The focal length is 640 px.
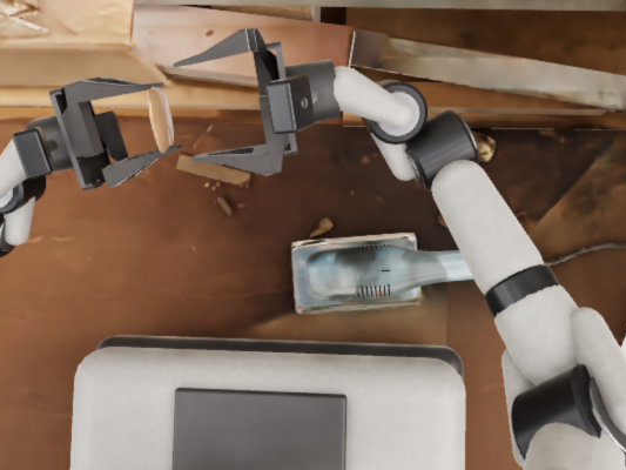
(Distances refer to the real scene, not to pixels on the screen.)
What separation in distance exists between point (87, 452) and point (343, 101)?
506mm

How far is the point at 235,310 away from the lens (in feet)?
3.068

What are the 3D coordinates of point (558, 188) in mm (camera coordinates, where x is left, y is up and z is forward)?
(-347, 66, 907)

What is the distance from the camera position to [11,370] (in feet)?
3.144

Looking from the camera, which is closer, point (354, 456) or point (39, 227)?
point (354, 456)

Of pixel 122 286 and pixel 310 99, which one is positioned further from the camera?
pixel 122 286

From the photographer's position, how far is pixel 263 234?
0.939 m

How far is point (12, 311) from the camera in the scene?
0.964 metres

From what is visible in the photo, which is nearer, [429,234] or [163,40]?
[163,40]

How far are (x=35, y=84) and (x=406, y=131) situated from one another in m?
0.568

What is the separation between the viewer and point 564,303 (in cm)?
53.4

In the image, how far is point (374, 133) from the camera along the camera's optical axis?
0.602 metres

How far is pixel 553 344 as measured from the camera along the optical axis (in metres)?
0.519

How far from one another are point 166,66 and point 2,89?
0.256 meters

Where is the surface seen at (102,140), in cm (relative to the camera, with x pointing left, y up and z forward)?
(22.1, 10.0, 67.3)

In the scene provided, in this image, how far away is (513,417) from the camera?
50.0 centimetres

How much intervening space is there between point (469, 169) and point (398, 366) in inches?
10.37

